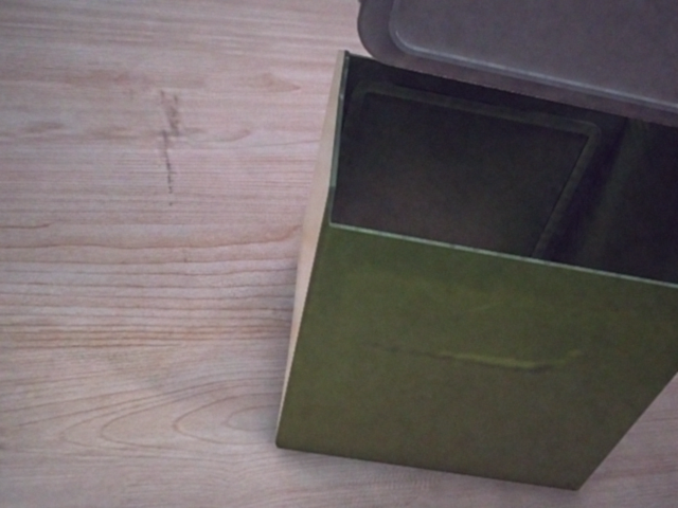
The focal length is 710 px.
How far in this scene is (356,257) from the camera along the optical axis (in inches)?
9.02

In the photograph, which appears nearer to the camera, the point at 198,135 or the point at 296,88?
the point at 198,135

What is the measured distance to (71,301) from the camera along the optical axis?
340 millimetres

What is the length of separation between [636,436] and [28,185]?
1.128 ft

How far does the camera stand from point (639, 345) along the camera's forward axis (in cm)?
25.2

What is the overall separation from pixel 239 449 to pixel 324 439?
0.118 ft

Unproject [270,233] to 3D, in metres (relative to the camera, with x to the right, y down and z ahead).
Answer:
(-0.039, -0.012, 0.405)

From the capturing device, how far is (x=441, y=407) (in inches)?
11.01

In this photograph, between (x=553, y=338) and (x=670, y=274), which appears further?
(x=670, y=274)

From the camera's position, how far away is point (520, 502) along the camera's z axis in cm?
30.8

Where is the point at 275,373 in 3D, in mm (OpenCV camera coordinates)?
(-29, 56, 333)

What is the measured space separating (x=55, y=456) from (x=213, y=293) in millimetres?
111

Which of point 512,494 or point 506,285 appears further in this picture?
point 512,494

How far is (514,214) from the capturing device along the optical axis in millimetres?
372

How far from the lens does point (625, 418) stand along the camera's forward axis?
0.918 ft

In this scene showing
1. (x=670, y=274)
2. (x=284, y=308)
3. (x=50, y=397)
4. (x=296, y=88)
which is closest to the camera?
(x=670, y=274)

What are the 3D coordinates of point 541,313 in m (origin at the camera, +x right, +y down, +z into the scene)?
(0.069, 0.020, 0.243)

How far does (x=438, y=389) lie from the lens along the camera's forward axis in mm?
272

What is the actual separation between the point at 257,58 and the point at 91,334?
298mm

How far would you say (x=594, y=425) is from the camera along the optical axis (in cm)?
28.4

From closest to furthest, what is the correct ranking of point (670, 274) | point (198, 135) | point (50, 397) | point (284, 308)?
point (670, 274), point (50, 397), point (284, 308), point (198, 135)

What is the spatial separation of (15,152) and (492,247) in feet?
0.908

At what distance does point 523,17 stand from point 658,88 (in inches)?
1.79
